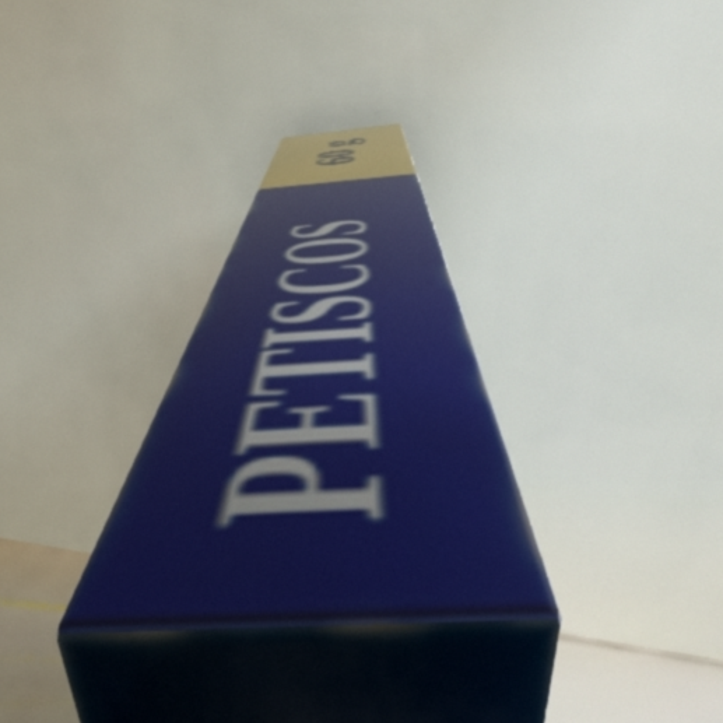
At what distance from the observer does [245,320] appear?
0.07 meters

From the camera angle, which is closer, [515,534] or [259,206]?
[515,534]

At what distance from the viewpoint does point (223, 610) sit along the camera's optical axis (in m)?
0.04

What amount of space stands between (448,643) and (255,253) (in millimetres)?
55

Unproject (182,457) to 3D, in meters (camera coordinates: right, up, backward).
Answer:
(-0.011, -0.006, -0.047)

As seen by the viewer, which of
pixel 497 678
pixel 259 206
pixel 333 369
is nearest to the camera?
pixel 497 678

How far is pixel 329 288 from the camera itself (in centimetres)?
7.0

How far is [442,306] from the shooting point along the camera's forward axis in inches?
2.53

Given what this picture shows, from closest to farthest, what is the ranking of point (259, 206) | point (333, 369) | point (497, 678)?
point (497, 678)
point (333, 369)
point (259, 206)

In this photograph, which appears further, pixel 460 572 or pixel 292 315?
pixel 292 315

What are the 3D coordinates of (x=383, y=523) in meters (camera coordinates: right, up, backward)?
(0.001, -0.009, -0.040)

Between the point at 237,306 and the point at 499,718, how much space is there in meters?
0.04

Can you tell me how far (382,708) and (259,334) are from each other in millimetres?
34

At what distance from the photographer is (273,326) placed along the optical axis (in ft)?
0.21

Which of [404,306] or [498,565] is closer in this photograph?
[498,565]

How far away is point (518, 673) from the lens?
0.04 metres

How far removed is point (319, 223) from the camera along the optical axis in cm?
8.9

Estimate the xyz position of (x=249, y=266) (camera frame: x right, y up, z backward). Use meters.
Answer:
(-0.012, 0.010, -0.077)

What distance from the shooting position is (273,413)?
51mm

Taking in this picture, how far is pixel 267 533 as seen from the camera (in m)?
0.04

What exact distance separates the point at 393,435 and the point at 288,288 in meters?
0.03
